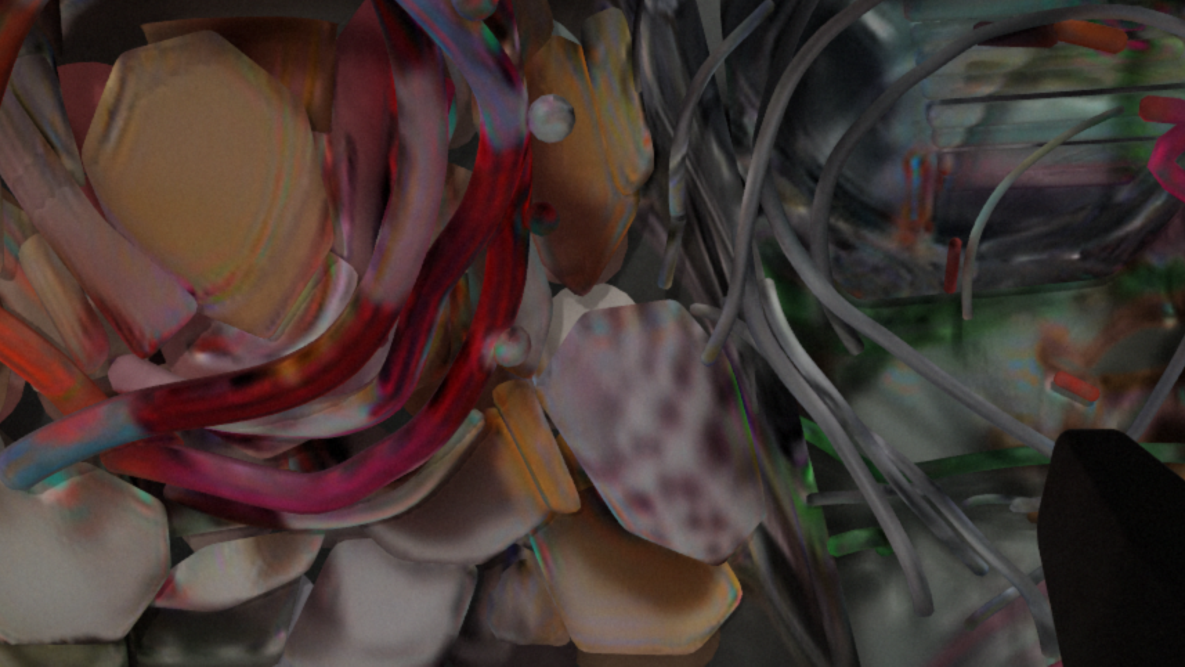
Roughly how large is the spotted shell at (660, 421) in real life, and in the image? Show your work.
True span ≈ 5.9 cm
Edges: (588, 311), (741, 544)
Apparent span = √((741 - 588)² + (544 - 311)²) = 279 px
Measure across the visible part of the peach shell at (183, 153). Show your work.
True span ≈ 6.1 cm
Edges: (103, 90), (321, 262)
Apparent span = √((321 - 103)² + (262 - 90)²) = 278 px
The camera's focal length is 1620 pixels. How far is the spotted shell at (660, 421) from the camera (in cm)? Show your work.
Distance = focal length · true span / apparent span = 1620 · 5.9 / 279 = 34.3 cm
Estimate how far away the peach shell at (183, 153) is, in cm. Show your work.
Distance = focal length · true span / apparent span = 1620 · 6.1 / 278 = 35.5 cm
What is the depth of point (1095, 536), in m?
0.107
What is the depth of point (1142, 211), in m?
0.362
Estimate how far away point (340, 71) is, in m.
0.363
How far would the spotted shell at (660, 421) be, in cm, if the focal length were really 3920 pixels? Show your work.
Distance = focal length · true span / apparent span = 3920 · 5.9 / 279 = 82.9 cm
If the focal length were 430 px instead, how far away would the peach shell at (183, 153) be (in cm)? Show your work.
Distance = focal length · true span / apparent span = 430 · 6.1 / 278 = 9.4 cm
